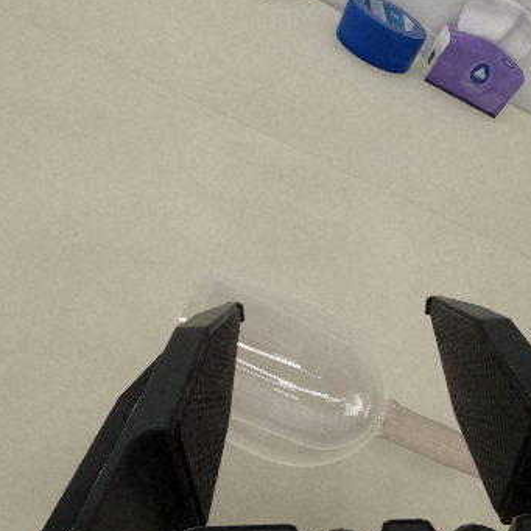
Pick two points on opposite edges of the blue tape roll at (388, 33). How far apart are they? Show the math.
True size ~ 11.4 cm
Edge pixels: (341, 14), (418, 52)
Apparent size = sqrt((418 - 341)**2 + (52 - 14)**2) = 86 px
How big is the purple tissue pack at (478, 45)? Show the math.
True size ~ 13.2 cm
Edge pixels: (442, 26), (521, 69)
Apparent size = sqrt((521 - 442)**2 + (69 - 26)**2) = 90 px
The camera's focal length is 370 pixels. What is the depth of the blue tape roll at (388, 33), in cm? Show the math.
Distance from the camera = focal length * true size / apparent size = 370 * 11.4 / 86 = 49.0 cm
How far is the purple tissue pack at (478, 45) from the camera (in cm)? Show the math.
Distance from the camera = focal length * true size / apparent size = 370 * 13.2 / 90 = 54.3 cm
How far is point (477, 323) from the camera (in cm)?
7.7
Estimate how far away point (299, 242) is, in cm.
26.6
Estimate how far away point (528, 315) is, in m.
0.317
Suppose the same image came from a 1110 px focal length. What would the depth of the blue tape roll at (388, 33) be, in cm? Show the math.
Distance from the camera = focal length * true size / apparent size = 1110 * 11.4 / 86 = 147.1 cm
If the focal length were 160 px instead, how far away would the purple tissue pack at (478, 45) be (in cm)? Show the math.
Distance from the camera = focal length * true size / apparent size = 160 * 13.2 / 90 = 23.5 cm
